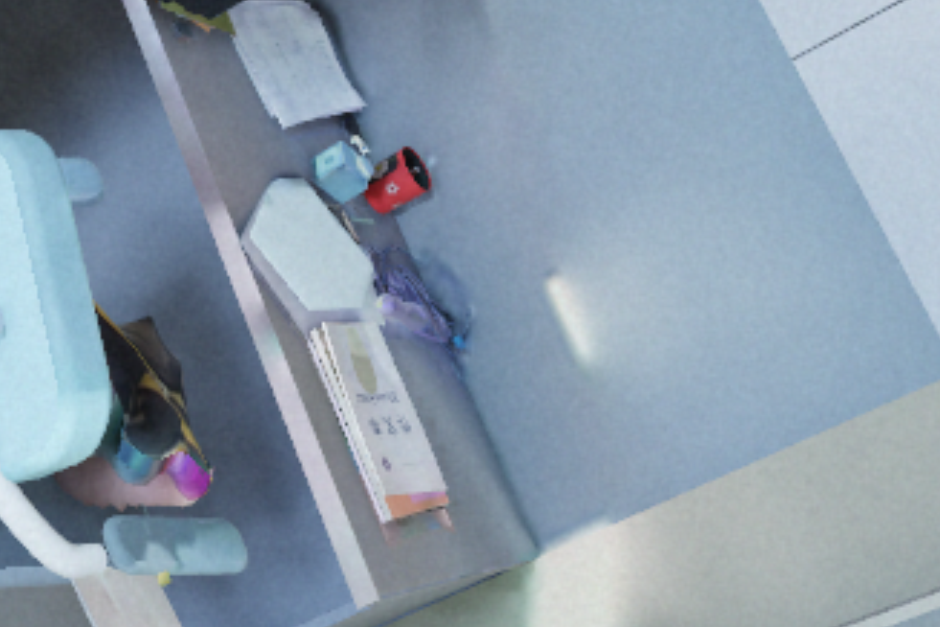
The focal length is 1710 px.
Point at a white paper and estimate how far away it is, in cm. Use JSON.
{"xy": [311, 268], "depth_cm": 253.8}
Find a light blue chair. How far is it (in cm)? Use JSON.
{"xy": [12, 266], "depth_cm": 205.1}
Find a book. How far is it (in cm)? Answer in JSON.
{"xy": [395, 510], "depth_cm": 236.6}
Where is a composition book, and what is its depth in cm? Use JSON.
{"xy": [409, 455], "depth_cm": 247.1}
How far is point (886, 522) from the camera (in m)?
2.449
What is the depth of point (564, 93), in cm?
279.5
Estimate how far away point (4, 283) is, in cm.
206.4
